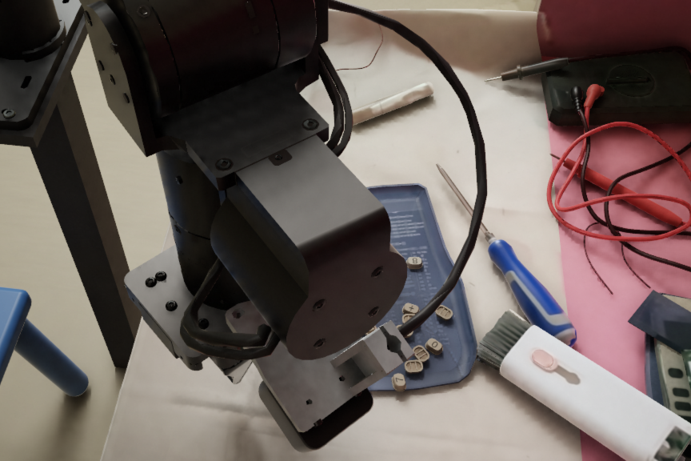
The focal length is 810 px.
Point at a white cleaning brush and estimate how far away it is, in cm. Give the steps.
Position in the image: (589, 410)
Edge pixels: (574, 424), (608, 371)
Size in pixels = sqrt((608 - 574)^2 + (424 - 371)^2) = 63 px
Real size: about 3.9 cm
Distance = focal length * real size / size in pixels = 810 * 3.9 / 63 = 50.1 cm
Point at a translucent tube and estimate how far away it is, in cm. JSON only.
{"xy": [361, 112], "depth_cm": 64.5}
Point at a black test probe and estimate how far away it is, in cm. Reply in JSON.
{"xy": [525, 70], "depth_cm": 66.9}
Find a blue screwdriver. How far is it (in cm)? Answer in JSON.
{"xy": [525, 287], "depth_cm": 54.2}
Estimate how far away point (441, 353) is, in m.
0.527
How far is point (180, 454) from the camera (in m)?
0.484
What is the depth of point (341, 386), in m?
0.384
